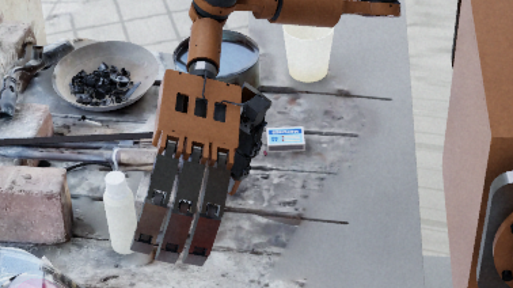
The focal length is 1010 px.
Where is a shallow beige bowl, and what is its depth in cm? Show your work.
Pixel: (139, 63)
Endpoints: (51, 76), (157, 76)
Apparent size = 157 - 51 = 106 px
True size ~ 20.3 cm
Depth = focal length * true size / apparent size = 1010 * 20.3 / 106 = 193.4 cm
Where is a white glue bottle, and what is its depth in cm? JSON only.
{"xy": [118, 219], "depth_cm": 157.3}
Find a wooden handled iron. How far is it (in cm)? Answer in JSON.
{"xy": [125, 160], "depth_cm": 164.2}
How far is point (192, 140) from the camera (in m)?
1.393
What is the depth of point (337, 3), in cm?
161.6
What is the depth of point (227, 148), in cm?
140.1
